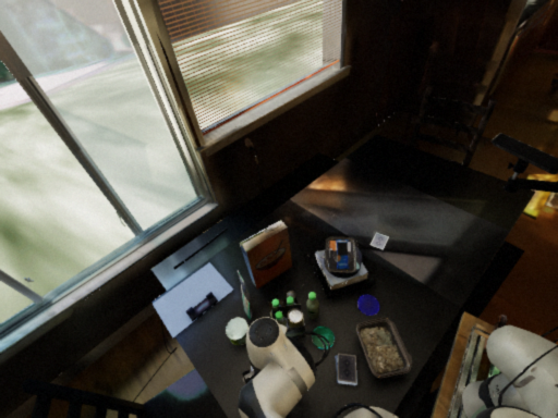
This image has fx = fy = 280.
The straight-line distance between the white rectangular sheet at (196, 286) and the orange cereal box at (271, 250) is 0.42 metres.
The spot at pixel (546, 409) and the spot at pixel (219, 290) are 1.07 metres apart.
The Euclidean distance from the spot at pixel (315, 111) to the spot at pixel (210, 268) measures 1.57 metres.
The spot at pixel (261, 251) lies at a distance from the spot at pixel (191, 377) of about 0.72 metres.
Comparing the spot at pixel (546, 409) with the white rectangular sheet at (196, 286), the object at greater depth is the white rectangular sheet at (196, 286).
Along the camera's viewing axis, the spot at pixel (261, 251) is 1.10 metres out.
The spot at pixel (219, 290) is at a depth of 1.26 metres.
The camera sees the orange cereal box at (271, 250) at a depth of 1.14 metres.
